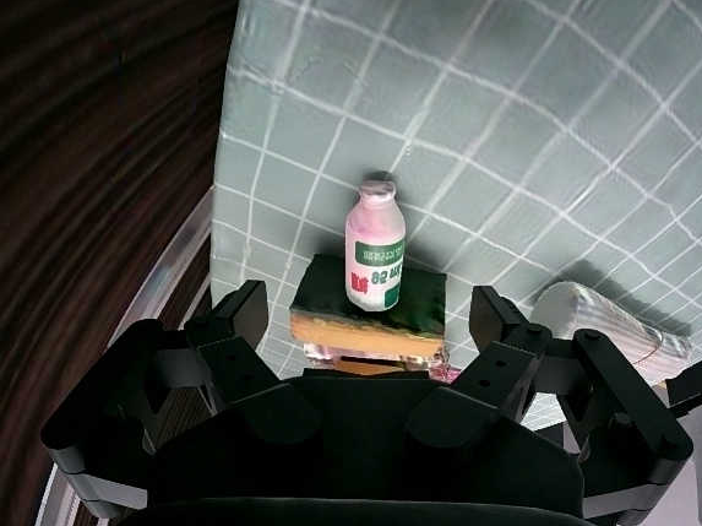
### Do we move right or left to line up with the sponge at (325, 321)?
left

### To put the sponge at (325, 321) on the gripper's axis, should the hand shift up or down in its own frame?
down

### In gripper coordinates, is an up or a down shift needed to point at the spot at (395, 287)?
down

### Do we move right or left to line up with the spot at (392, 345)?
right

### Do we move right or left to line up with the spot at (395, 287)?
right

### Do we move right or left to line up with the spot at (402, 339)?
right

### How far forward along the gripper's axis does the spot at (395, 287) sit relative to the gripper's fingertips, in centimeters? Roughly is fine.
8

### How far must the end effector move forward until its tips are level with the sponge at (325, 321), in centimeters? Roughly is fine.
7

